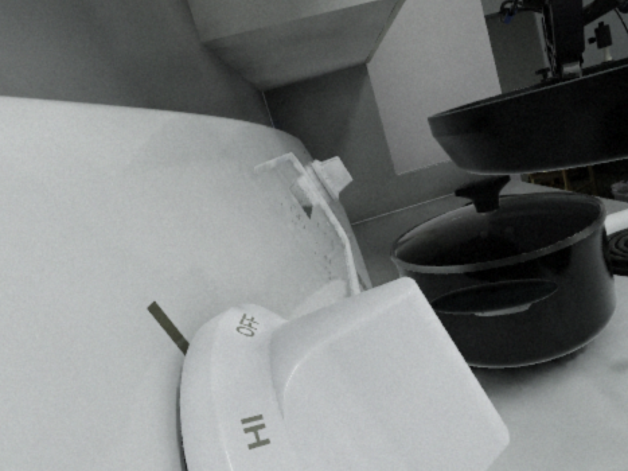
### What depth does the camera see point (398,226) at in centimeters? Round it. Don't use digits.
One hundred nine centimetres

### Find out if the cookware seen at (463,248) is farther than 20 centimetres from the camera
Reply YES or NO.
YES

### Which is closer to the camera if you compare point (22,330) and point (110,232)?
Point (22,330)

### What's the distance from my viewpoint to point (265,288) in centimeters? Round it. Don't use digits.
Twelve centimetres

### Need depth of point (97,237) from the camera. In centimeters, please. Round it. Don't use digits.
Seven centimetres

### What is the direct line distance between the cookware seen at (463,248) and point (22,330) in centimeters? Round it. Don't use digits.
Thirty-eight centimetres

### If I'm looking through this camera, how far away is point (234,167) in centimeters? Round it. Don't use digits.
Sixteen centimetres

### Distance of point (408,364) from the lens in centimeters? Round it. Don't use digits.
Seven centimetres

